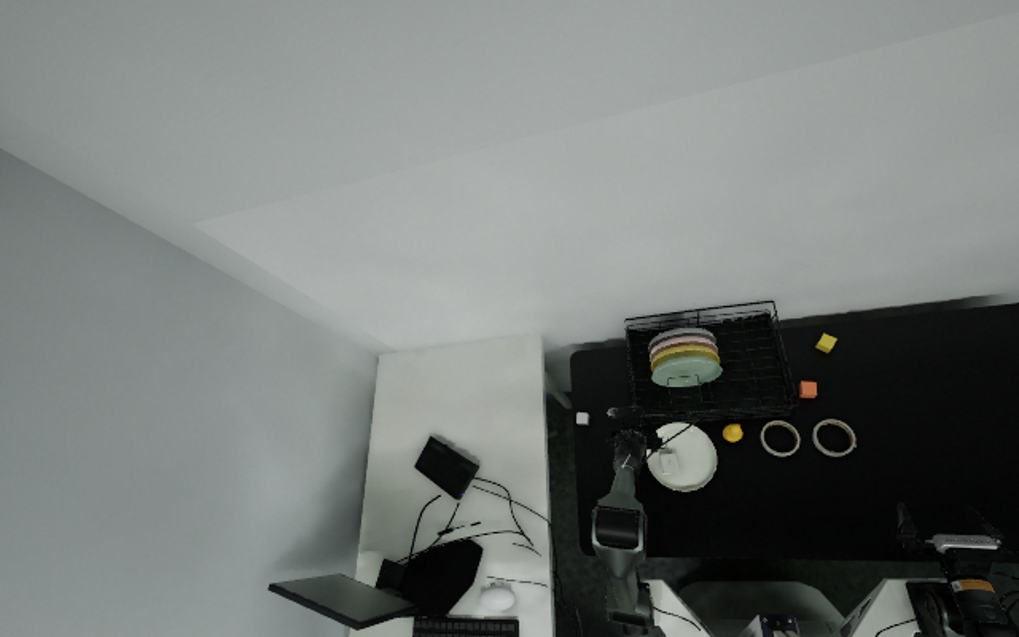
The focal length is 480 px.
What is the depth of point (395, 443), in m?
1.54
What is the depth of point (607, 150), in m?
0.80
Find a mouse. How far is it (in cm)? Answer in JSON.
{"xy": [503, 597], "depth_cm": 123.5}
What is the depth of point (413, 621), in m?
1.31
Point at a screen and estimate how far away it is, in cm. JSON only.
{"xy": [331, 596], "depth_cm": 111.3}
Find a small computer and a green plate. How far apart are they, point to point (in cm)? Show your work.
Small computer: pixel (441, 472), depth: about 141.9 cm
Green plate: pixel (693, 368), depth: about 132.9 cm
Offset in the image plane: about 77.9 cm
Depth offset = 141.9 - 132.9 = 9.0 cm
Distance = sqrt(offset in the image plane^2 + depth offset^2) = sqrt(77.9^2 + 9.0^2) = 78.4 cm
